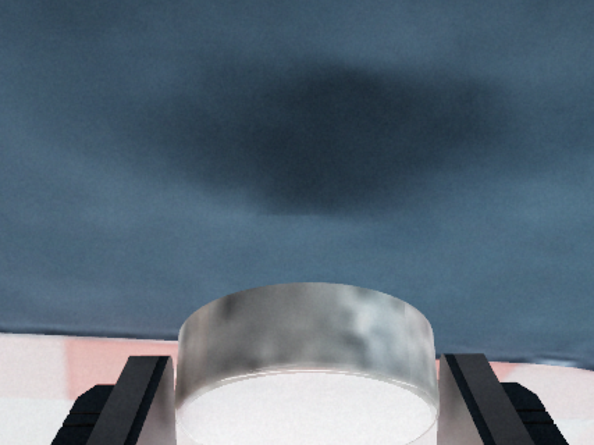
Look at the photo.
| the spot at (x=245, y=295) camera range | 14.0 cm |
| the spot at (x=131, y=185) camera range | 17.4 cm |
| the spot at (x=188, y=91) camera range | 15.1 cm |
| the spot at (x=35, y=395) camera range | 25.7 cm |
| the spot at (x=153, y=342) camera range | 23.1 cm |
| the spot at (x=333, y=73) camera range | 14.9 cm |
